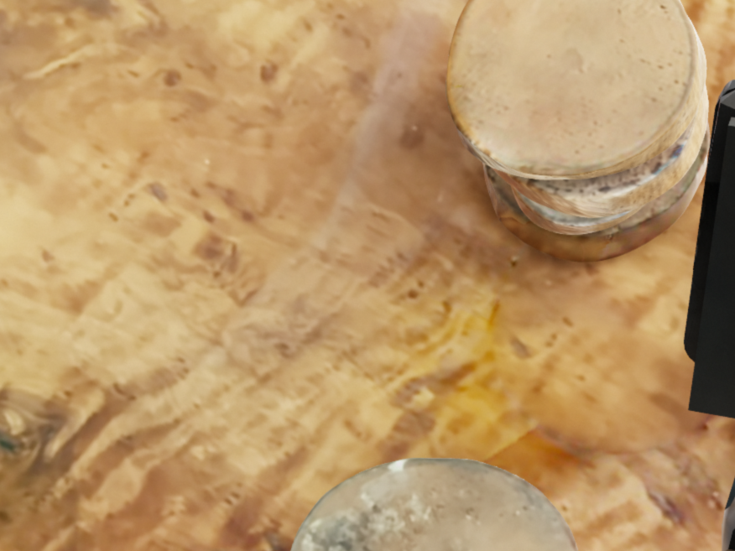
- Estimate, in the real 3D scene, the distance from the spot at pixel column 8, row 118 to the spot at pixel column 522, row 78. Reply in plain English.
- Estimated: 7.9 inches.
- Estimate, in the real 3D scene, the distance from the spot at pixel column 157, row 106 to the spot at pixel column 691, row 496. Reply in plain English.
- Estimated: 8.7 inches.
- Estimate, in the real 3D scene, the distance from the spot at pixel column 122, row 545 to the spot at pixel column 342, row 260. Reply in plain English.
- Estimated: 4.6 inches.
